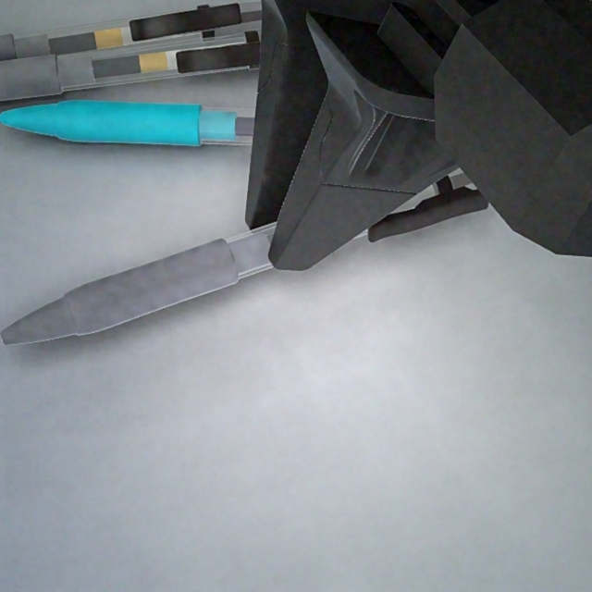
<question>Tell me the distance between the camera and the grey pen grip near x=32, y=73. Tell me briefly.</question>
<answer>About 362 mm.</answer>
<question>Tell me the distance between the camera and the teal pen grip near x=84, y=113. Tell me briefly.</question>
<answer>About 348 mm.</answer>
<question>Tell me the distance between the camera and pixel x=573, y=171. Tell me briefly.</question>
<answer>About 190 mm.</answer>
<question>Tell me the distance between the camera and pixel x=530, y=125. Tell me briefly.</question>
<answer>About 195 mm.</answer>
<question>Tell me the distance between the camera and pixel x=306, y=215. Tell me briefly.</question>
<answer>About 285 mm.</answer>
